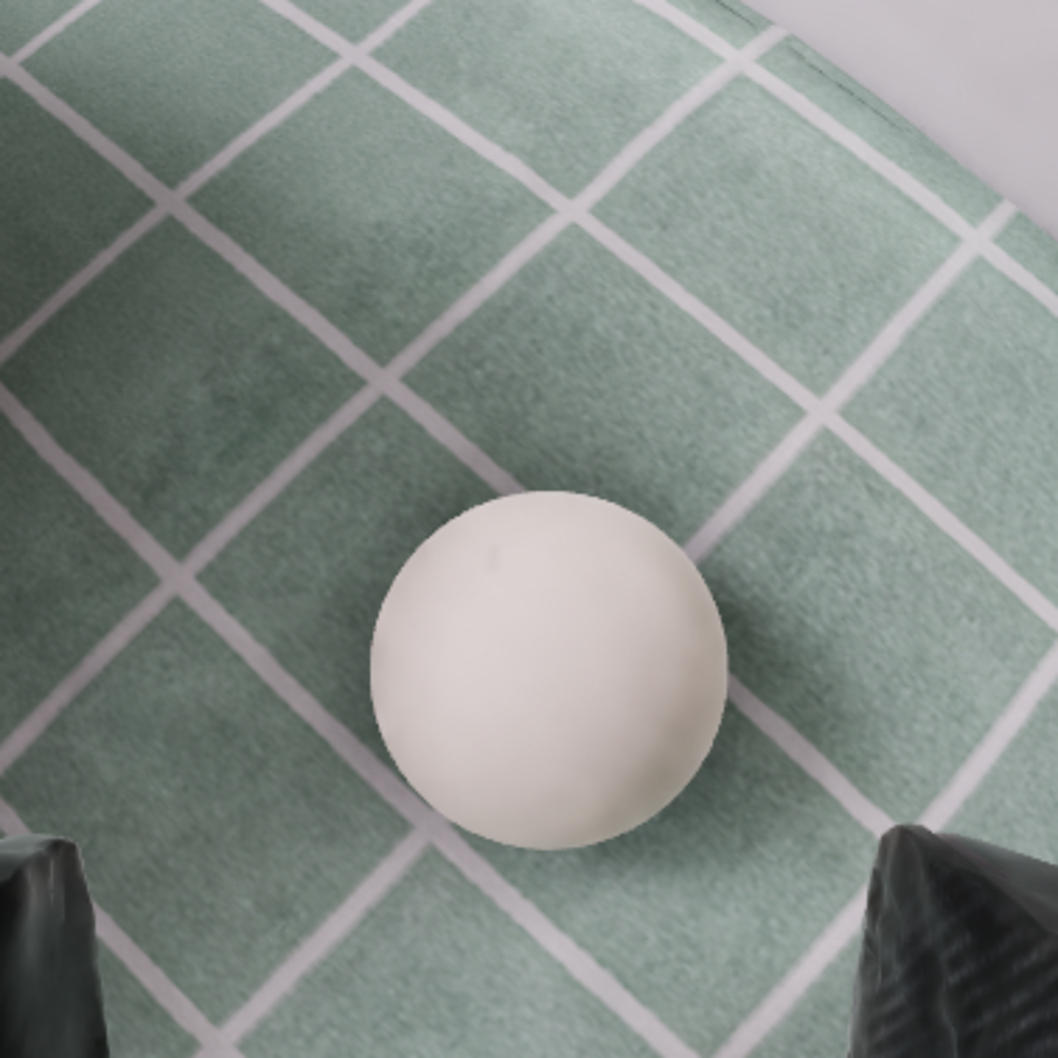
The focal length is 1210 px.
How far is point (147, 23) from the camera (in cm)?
18.5
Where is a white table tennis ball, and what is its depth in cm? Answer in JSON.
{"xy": [498, 649], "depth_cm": 11.7}
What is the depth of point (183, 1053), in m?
0.144
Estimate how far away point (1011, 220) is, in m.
0.172
